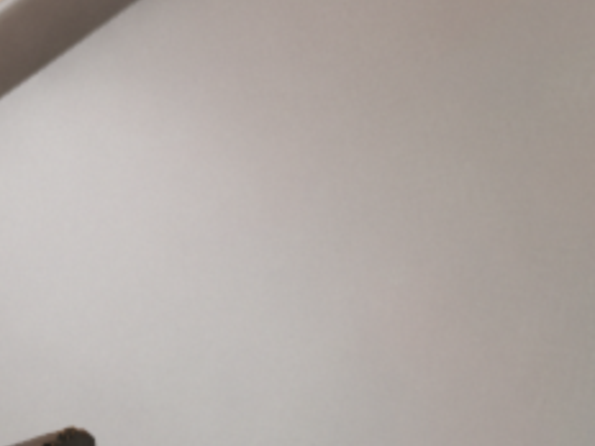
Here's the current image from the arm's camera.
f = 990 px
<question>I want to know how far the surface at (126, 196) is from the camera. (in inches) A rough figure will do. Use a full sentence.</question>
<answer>The surface at (126, 196) is at a depth of 11 in.</answer>
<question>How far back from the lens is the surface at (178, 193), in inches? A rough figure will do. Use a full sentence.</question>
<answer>The camera's distance to the surface at (178, 193) comes out to 11 in.</answer>
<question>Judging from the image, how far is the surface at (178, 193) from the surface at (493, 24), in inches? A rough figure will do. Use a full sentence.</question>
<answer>A straight line from the surface at (178, 193) to the surface at (493, 24) would be 4 in long.</answer>
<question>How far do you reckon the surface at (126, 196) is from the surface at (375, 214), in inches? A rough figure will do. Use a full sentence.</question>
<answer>The vector from the surface at (126, 196) to the surface at (375, 214) has a length of 3 in.</answer>
